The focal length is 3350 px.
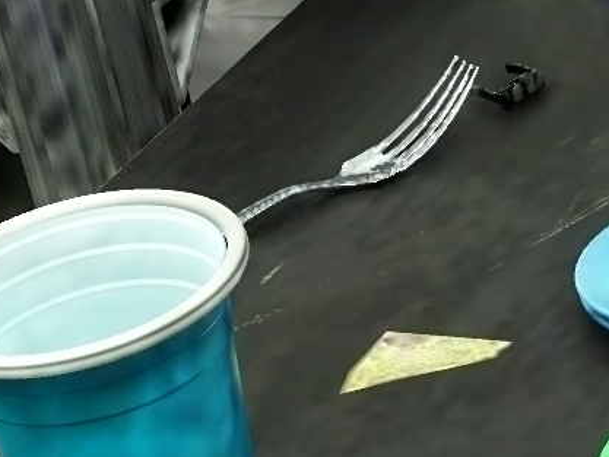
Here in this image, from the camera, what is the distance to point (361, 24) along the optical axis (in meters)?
1.388

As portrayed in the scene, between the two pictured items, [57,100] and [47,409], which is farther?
[57,100]

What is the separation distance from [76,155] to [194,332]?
18.47 inches

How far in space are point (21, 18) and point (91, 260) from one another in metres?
0.389

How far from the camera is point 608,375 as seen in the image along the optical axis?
1.092m

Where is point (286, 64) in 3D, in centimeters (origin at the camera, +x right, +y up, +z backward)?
(-0.7, 6.7, -136.9)

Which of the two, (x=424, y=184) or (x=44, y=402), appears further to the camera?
(x=424, y=184)

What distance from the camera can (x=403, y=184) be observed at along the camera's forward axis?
1248mm

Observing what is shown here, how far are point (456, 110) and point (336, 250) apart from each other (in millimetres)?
82

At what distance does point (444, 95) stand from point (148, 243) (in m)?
0.285

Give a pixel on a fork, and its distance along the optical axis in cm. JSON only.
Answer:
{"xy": [386, 165], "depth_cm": 126.0}

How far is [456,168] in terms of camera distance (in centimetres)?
125.0

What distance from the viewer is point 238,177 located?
1.286m

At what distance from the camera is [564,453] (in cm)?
105.6

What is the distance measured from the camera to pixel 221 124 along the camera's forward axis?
133.1 centimetres

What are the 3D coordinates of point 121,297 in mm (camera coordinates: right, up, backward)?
(-55, -21, -1016)

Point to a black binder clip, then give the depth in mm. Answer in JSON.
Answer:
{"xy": [517, 89], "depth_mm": 1284}

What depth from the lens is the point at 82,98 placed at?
1.390 meters

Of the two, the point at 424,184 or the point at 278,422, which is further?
the point at 424,184
